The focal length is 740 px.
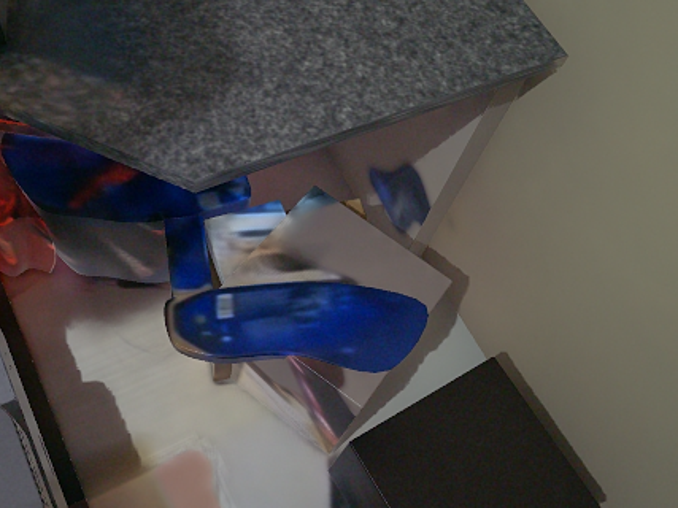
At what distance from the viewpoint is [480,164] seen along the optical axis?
4.581ft

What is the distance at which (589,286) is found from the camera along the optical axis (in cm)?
124.8

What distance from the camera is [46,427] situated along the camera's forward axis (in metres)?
1.408

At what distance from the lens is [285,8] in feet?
3.413

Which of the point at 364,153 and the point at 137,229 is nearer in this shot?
the point at 137,229

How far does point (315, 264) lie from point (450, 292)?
0.487 m

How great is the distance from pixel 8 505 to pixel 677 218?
1000mm

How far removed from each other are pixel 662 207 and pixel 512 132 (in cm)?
31.5

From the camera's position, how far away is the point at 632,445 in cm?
130.2

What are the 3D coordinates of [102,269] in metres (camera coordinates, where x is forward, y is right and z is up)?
(1.514, -0.488, -0.031)

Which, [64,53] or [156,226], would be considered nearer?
[64,53]

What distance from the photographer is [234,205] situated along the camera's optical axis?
1.344 metres

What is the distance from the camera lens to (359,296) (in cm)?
128.3

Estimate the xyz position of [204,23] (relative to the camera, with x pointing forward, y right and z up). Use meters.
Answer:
(1.002, -0.184, 0.314)

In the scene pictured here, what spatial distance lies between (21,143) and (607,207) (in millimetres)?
1004

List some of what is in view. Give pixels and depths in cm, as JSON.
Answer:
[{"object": "white pack", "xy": [224, 245], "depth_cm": 129.6}]

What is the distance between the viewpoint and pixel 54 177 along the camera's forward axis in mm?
1302

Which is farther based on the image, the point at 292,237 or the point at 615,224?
the point at 292,237
